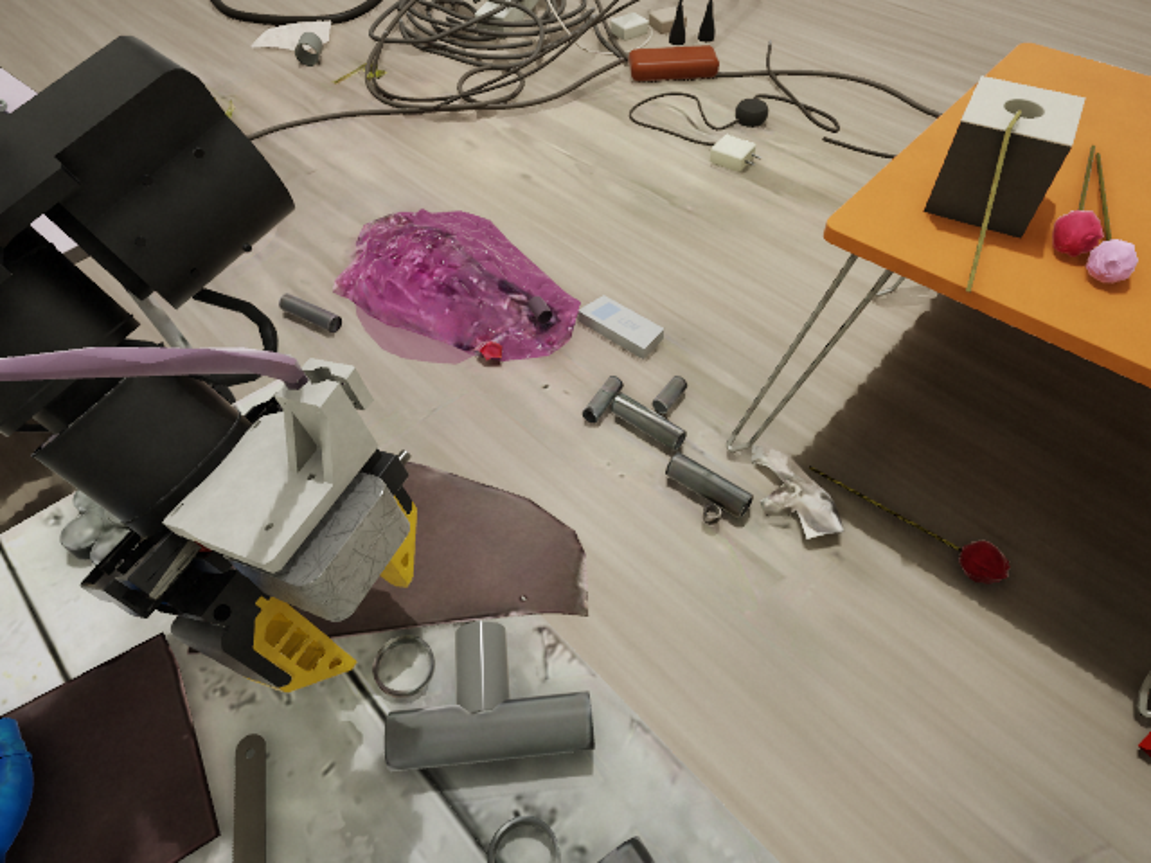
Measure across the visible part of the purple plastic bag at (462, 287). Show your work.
True size ≈ 31.4 cm
Endpoints: (334, 281), (566, 292)
Apparent size = sqrt((566 - 334)^2 + (292 - 281)^2) = 232 px
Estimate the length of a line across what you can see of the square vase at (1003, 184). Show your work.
True size ≈ 8.1 cm
Endpoints: (945, 158), (1041, 201)
Apparent size = sqrt((1041 - 945)^2 + (201 - 158)^2) = 105 px
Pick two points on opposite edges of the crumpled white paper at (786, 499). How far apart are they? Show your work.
True size ≈ 5.9 cm
Endpoints: (770, 515), (809, 477)
Apparent size = sqrt((809 - 770)^2 + (515 - 477)^2) = 54 px
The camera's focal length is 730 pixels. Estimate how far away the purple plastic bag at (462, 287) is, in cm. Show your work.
Depth = focal length * true size / apparent size = 730 * 31.4 / 232 = 98.8 cm
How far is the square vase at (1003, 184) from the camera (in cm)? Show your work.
Depth = focal length * true size / apparent size = 730 * 8.1 / 105 = 56.3 cm
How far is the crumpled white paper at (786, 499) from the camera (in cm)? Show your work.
Depth = focal length * true size / apparent size = 730 * 5.9 / 54 = 79.8 cm
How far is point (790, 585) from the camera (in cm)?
71.3
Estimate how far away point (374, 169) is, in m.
1.179
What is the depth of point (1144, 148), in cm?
69.1
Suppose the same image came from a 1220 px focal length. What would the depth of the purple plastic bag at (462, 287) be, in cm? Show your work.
Depth = focal length * true size / apparent size = 1220 * 31.4 / 232 = 165.1 cm
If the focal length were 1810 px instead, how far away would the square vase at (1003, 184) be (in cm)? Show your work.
Depth = focal length * true size / apparent size = 1810 * 8.1 / 105 = 139.6 cm
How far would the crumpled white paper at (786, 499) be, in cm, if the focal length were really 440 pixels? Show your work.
Depth = focal length * true size / apparent size = 440 * 5.9 / 54 = 48.1 cm
